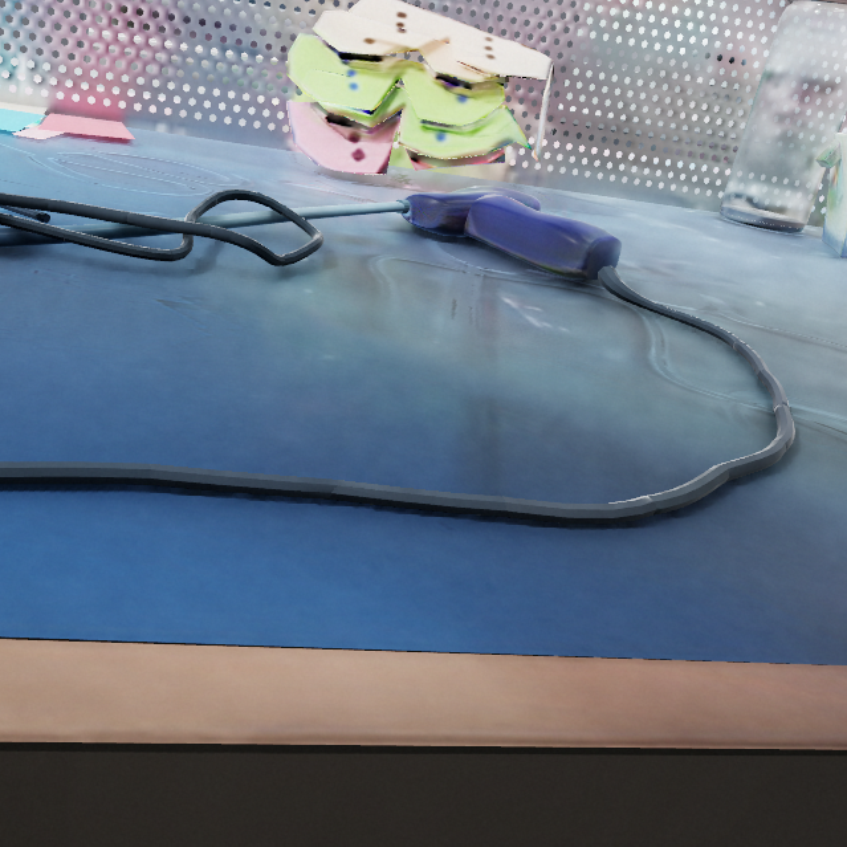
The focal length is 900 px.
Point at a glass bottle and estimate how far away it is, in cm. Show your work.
Location: (765, 188)
Edge pixels: (759, 227), (833, 4)
Apparent size = √((833 - 759)² + (227 - 4)²) = 235 px
Real size ≈ 16.4 cm
Depth = focal length × real size / apparent size = 900 × 16.4 / 235 = 62.8 cm
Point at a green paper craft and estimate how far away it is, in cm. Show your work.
Location: (505, 130)
Edge pixels: (319, 102), (528, 142)
Apparent size = √((528 - 319)² + (142 - 102)²) = 213 px
Real size ≈ 13.7 cm
Depth = focal length × real size / apparent size = 900 × 13.7 / 213 = 57.9 cm
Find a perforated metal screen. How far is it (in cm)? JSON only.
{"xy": [530, 176], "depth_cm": 71.6}
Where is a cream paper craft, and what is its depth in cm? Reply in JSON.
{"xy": [505, 55], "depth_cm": 58.0}
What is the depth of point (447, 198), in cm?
43.7
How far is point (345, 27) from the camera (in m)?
0.589
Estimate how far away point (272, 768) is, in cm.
11.7
